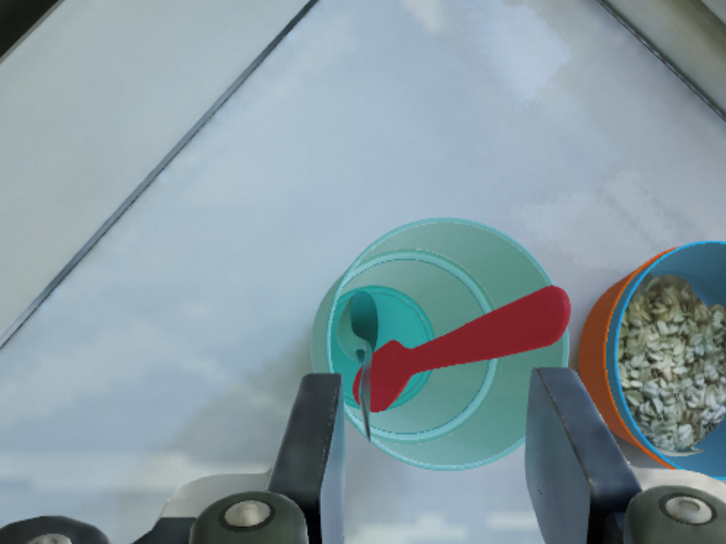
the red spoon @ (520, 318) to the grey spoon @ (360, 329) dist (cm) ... 12.3
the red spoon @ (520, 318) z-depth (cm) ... 25.7
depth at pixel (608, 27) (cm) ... 43.7
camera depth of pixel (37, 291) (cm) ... 36.2
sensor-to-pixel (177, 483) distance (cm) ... 36.0
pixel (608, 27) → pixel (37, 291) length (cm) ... 34.9
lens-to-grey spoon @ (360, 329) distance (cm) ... 36.5
